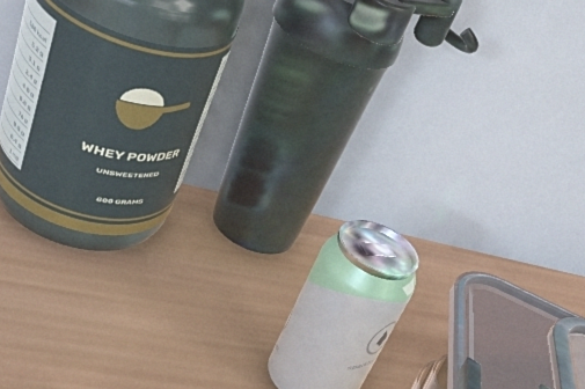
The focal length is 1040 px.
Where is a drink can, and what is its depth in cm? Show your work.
Pixel: (370, 272)
Opposite edges: (299, 294), (387, 338)
Apparent span = √((387 - 299)² + (338 - 294)²) = 98 px
Actual span ≈ 6.2 cm
Depth = focal length · actual span / apparent span = 1040 · 6.2 / 98 = 65.8 cm
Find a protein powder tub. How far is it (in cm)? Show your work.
Pixel: (102, 94)
Opposite edges: (5, 90), (199, 132)
Apparent span = √((199 - 5)² + (132 - 90)²) = 198 px
Actual span ≈ 12.9 cm
Depth = focal length · actual span / apparent span = 1040 · 12.9 / 198 = 67.8 cm
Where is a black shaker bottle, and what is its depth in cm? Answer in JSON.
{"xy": [284, 140], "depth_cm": 73.8}
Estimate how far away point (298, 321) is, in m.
0.66
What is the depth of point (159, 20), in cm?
62.2
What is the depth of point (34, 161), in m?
0.69
